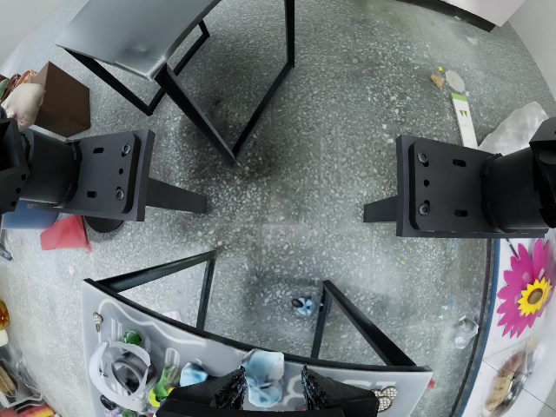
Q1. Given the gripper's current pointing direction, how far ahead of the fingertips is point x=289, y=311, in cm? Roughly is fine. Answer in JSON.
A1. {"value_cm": 40}

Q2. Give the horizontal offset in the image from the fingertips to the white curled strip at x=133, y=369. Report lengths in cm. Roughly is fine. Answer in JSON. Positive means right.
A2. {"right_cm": -12}

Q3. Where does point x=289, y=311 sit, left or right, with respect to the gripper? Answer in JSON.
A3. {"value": "right"}

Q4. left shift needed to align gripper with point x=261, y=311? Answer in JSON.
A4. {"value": true}

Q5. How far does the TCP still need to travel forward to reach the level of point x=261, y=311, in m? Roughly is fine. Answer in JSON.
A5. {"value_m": 0.41}

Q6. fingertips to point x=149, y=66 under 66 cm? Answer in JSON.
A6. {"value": true}

